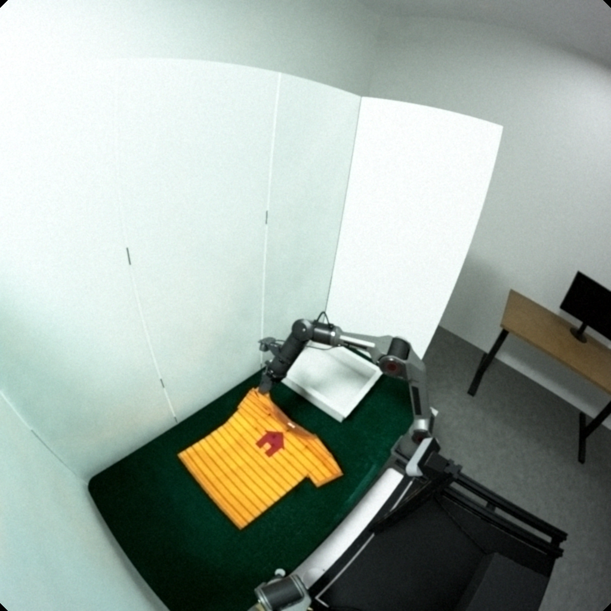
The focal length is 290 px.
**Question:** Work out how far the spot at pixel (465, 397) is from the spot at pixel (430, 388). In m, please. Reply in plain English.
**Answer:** That's roughly 0.33 meters.

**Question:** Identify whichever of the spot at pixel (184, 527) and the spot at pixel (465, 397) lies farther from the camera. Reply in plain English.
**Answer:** The spot at pixel (465, 397) sits farther back.

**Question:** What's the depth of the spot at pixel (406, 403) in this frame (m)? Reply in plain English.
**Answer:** I'd say 1.10 meters.

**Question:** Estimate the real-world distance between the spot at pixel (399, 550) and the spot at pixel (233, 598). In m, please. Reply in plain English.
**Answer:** Roughly 0.48 meters.

